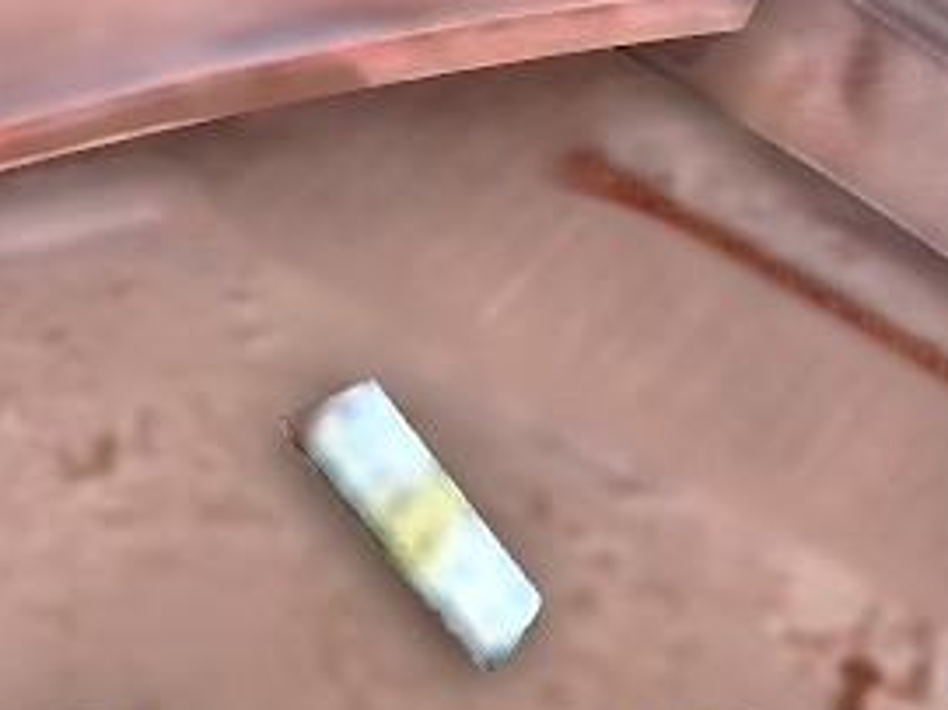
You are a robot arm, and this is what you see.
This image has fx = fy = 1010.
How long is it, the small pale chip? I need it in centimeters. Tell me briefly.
Looks like 3.9 centimetres.

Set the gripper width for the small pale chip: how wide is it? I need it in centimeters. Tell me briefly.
Somewhere near 1.3 centimetres.

